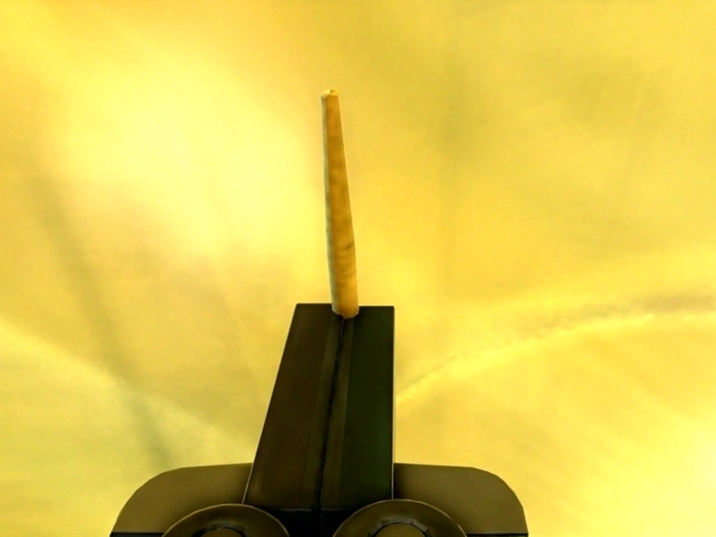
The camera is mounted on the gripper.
- depth reading for the thin wooden stick located at (333, 175) (inches): 3
- point (290, 402) depth value (inches): 3
- sensor-to-point (466, 523) distance (inches): 3
- point (242, 486) camera range (inches): 3
- estimated depth of point (457, 501) (inches): 3
- farther object (point (262, 529) | point (339, 358)): point (339, 358)
- depth reading for point (418, 481) (inches): 3
